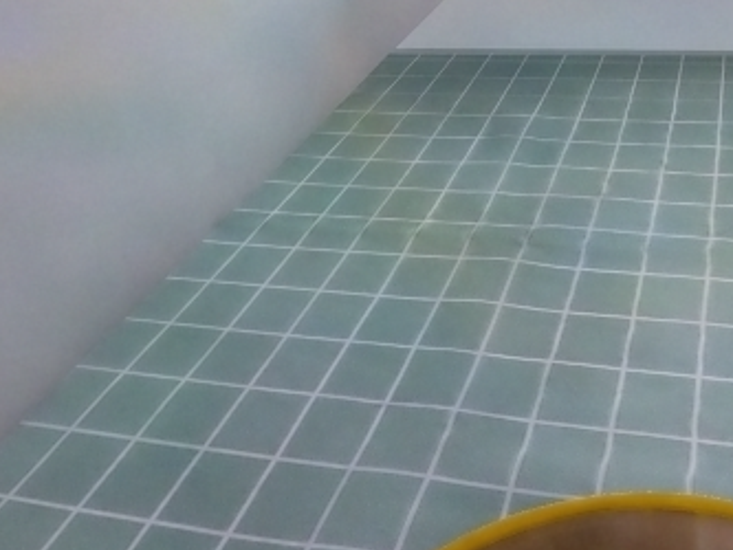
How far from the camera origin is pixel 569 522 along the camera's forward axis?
34.4cm

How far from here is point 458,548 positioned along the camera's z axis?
1.089 ft

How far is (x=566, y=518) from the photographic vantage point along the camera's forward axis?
0.340 m

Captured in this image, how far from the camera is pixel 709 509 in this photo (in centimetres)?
33.0

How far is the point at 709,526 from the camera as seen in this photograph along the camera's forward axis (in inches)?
13.22

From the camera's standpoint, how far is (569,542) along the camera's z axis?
348 mm

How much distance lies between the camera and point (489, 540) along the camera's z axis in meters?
0.336

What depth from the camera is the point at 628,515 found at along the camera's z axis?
1.123ft
